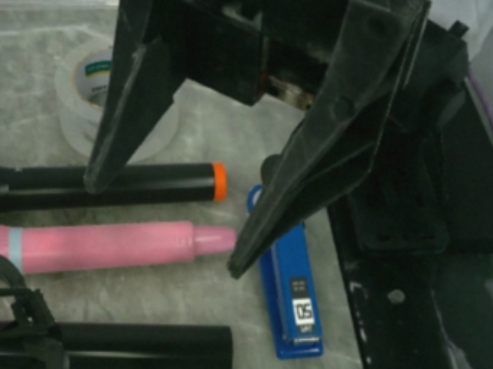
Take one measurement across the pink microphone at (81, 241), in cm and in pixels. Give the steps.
Real span ≈ 3.3 cm
Endpoints: (81, 226), (81, 269)
Apparent span = 269 − 226 = 43 px
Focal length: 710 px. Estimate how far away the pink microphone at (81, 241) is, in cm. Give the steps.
Depth = focal length × real span / apparent span = 710 × 3.3 / 43 = 54.5 cm
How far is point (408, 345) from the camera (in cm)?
53.1
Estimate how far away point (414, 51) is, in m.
0.253
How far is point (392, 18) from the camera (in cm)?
23.3
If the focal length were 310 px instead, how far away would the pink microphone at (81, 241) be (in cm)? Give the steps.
Depth = focal length × real span / apparent span = 310 × 3.3 / 43 = 23.8 cm
